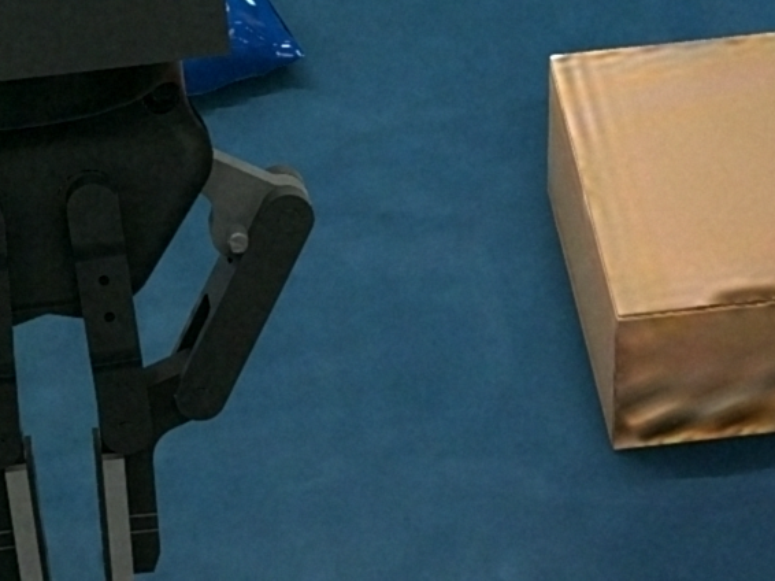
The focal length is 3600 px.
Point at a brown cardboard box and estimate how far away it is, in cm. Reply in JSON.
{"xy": [768, 307], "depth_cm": 102.8}
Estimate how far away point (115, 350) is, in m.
0.832
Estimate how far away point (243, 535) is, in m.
1.044
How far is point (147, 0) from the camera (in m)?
0.749
